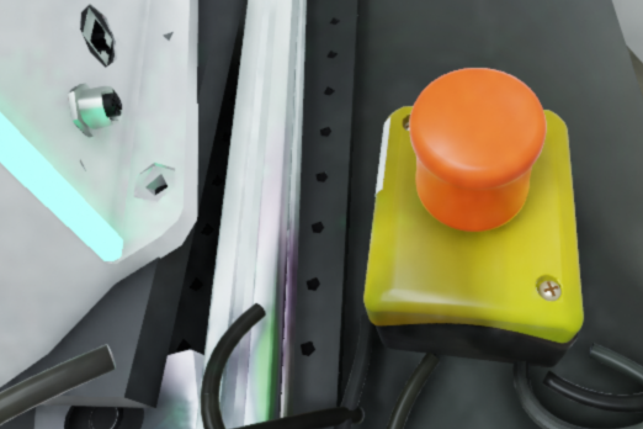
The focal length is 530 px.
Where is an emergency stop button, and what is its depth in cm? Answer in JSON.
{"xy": [471, 169], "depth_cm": 13.6}
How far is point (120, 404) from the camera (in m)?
0.18
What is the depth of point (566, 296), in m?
0.16
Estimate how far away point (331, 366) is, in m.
0.20
